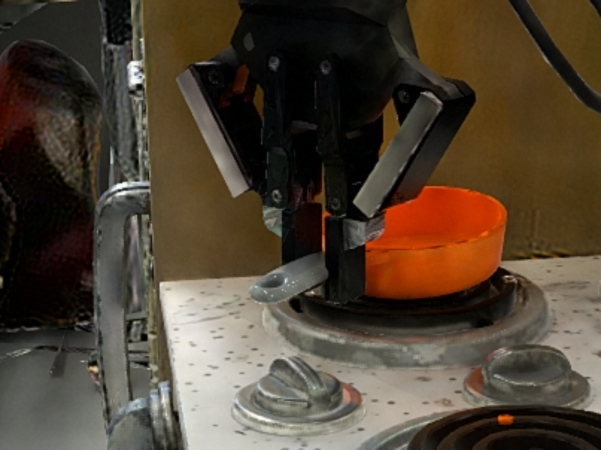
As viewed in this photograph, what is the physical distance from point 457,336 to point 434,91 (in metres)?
0.123

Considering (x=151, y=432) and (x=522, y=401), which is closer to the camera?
(x=522, y=401)

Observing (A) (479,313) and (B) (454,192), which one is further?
(B) (454,192)

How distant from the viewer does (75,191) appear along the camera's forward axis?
2.339 meters

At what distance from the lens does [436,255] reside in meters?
0.698

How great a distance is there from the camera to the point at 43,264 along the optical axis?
2317mm

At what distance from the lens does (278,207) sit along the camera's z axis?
673 mm

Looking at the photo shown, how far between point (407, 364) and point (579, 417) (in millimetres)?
112

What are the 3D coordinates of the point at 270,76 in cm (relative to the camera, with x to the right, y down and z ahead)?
(-1.2, -6.1, 65.6)

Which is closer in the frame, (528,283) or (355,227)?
(355,227)

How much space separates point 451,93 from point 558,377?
124 millimetres

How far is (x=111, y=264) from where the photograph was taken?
848 mm

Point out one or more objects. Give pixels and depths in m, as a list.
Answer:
- hob knob (548,373): 0.644 m
- oven knob (139,438): 0.739 m

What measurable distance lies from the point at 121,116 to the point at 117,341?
1154 mm

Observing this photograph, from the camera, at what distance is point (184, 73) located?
2.239 feet

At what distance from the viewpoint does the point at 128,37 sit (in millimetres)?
1960

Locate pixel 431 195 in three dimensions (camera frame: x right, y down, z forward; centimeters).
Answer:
(6.4, -1.4, 77.6)

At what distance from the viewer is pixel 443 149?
64.7 centimetres
